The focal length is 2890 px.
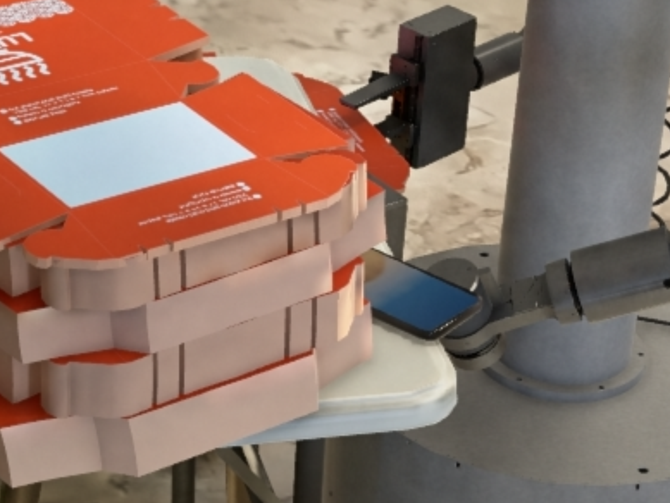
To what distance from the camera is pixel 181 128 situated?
223.5 centimetres

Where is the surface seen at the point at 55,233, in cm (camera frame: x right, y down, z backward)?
(-20.0, -1.3, -207.8)

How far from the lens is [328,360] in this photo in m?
2.268

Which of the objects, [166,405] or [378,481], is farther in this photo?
[378,481]

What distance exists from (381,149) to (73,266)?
106.3cm

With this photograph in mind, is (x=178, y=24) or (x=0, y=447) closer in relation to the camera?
(x=0, y=447)

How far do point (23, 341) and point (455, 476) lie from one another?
1.016 m

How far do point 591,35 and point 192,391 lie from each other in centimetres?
91.5

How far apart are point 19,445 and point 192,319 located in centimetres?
15.5

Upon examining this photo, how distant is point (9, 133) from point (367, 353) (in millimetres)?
340

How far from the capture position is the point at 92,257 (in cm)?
205.1

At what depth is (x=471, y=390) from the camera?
10.276 feet

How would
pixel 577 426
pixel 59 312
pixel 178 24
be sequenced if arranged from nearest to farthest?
pixel 59 312 < pixel 178 24 < pixel 577 426

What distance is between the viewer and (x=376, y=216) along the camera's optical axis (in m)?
2.264

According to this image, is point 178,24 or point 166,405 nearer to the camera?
point 166,405

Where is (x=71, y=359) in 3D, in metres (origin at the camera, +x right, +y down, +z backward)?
(-0.191, 0.078, -2.099)

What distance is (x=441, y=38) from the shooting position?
316.2cm

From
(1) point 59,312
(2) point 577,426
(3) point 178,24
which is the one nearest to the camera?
(1) point 59,312

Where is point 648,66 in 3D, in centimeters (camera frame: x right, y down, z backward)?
(32.2, -19.0, -296.0)

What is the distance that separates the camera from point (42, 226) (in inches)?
82.30

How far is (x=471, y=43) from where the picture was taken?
3207 millimetres

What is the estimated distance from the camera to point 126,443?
2135 mm

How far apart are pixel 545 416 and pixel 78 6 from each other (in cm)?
89.7
